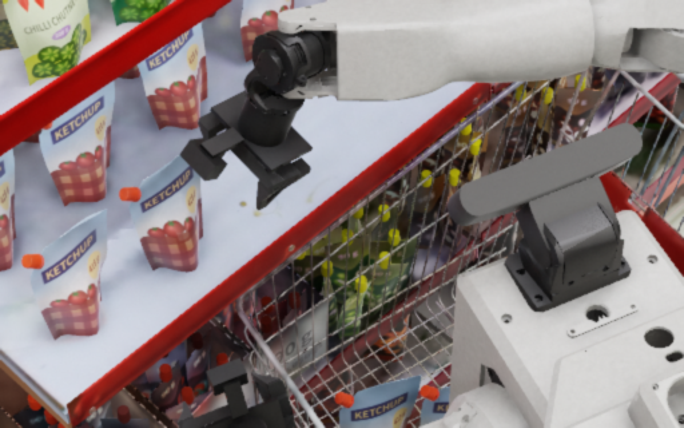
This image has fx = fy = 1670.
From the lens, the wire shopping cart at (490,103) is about 2.27 metres away.
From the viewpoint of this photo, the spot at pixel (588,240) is 1.41 metres away.
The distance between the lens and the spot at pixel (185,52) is 2.16 metres.
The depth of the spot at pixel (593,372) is 1.32 metres.
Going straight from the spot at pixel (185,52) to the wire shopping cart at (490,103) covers 0.42 metres.
